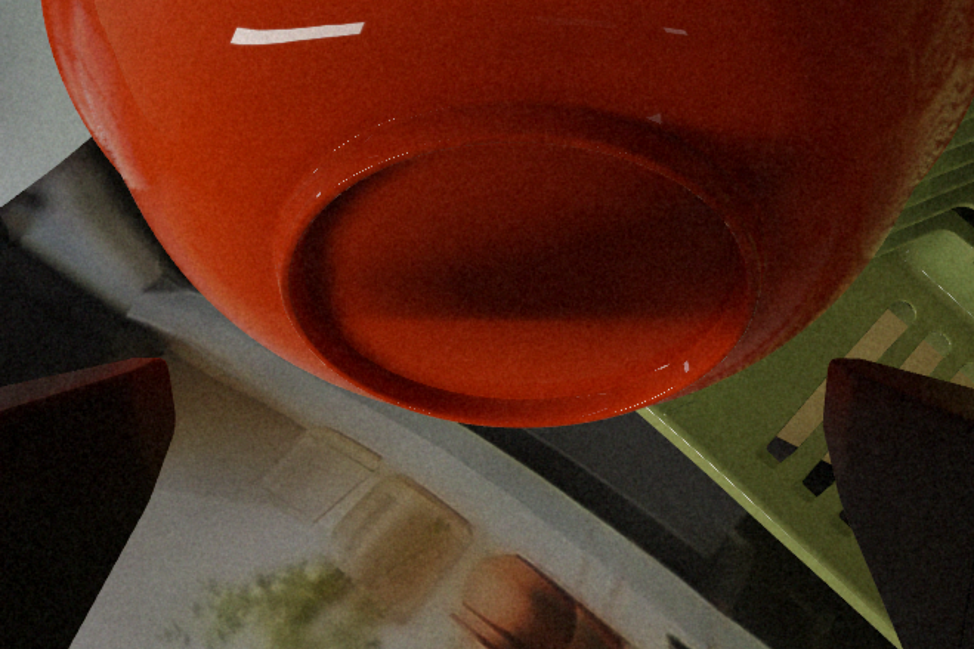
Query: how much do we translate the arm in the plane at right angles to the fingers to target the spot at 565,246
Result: Correction is 0.9 cm to the right and 1.3 cm up.
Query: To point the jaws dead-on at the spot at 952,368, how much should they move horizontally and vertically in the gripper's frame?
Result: The in-plane displacement from the gripper axis to the spot at 952,368 amounts to 17.6 cm to the right and 18.5 cm down.
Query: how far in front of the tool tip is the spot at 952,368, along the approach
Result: Around 35.4 cm forward.
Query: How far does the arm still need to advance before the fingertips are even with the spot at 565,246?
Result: Estimated 1.5 cm.
